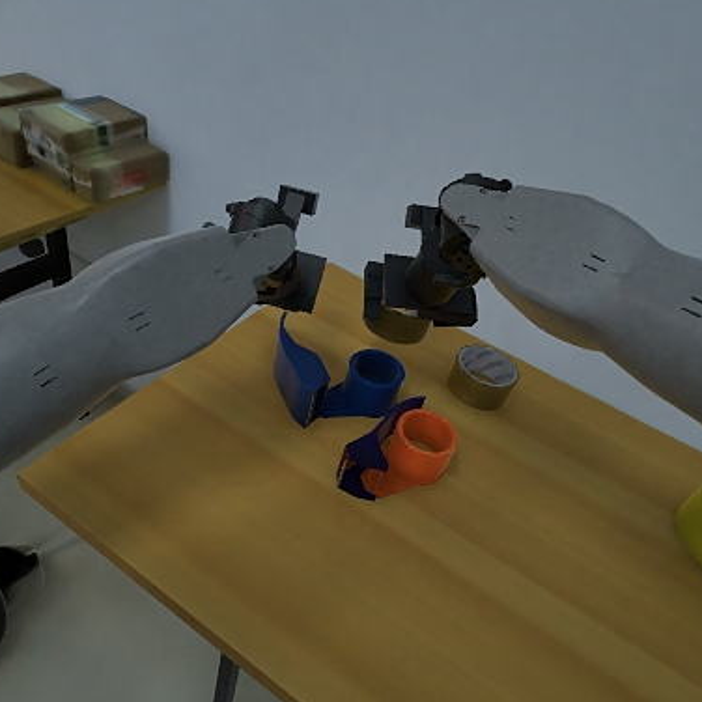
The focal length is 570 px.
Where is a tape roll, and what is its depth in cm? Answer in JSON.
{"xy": [486, 359], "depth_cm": 82.4}
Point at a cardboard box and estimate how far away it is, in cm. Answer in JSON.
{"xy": [71, 126], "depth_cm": 96.8}
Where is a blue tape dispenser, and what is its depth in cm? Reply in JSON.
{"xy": [307, 379], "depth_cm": 66.2}
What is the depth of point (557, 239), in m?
0.431
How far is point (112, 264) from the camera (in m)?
0.412
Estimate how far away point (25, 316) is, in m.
0.387
